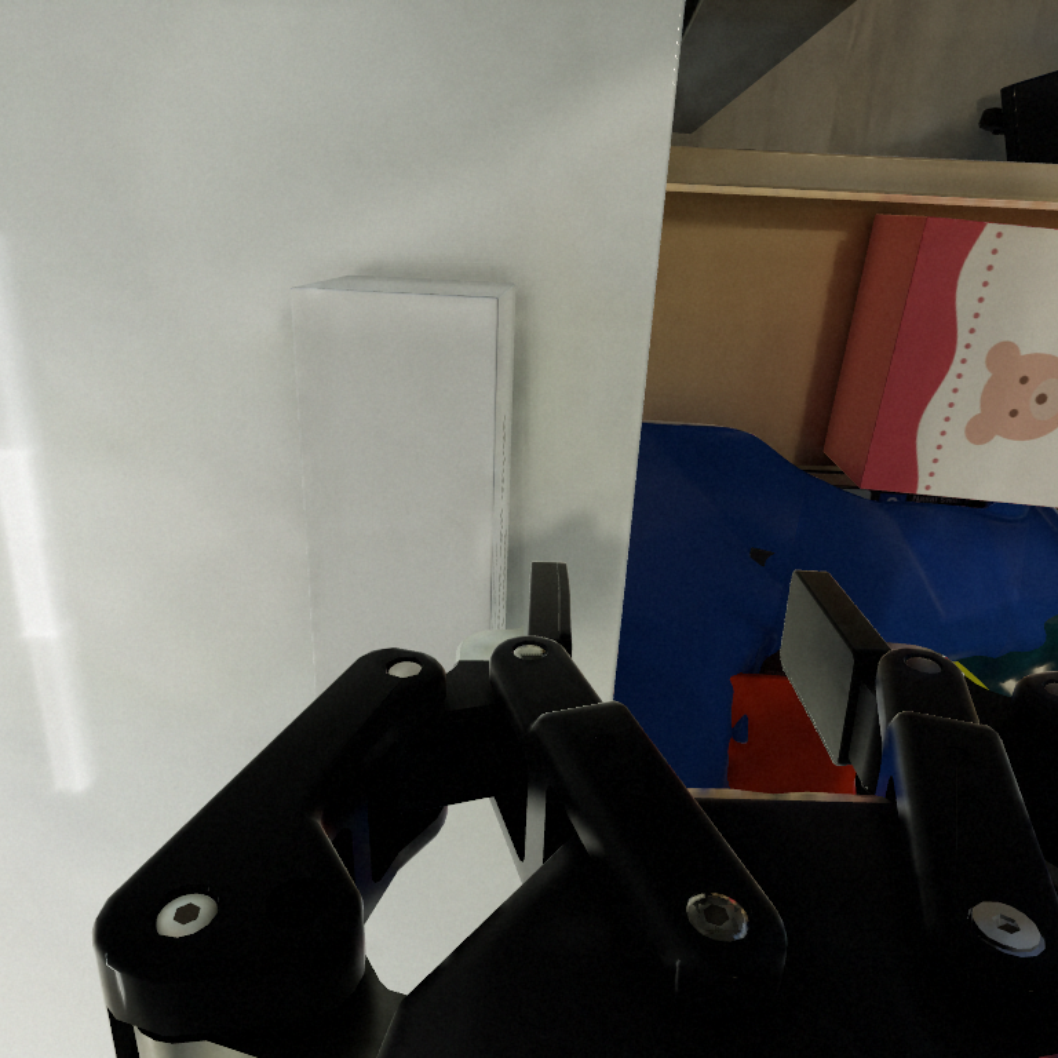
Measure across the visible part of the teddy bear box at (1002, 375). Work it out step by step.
Physical span: about 13.1 cm
Opposite edges: (990, 501), (1017, 224)
Span in pixels = sqrt((1017 - 990)^2 + (501 - 224)^2) = 278 px
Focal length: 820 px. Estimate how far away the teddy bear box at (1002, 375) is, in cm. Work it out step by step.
Distance from the camera = focal length * physical span / span in pixels = 820 * 13.1 / 278 = 38.6 cm
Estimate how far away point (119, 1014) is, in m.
0.074
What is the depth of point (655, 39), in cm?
23.8
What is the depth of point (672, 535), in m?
0.436
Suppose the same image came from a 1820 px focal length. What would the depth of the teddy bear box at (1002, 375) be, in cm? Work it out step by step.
Distance from the camera = focal length * physical span / span in pixels = 1820 * 13.1 / 278 = 85.8 cm
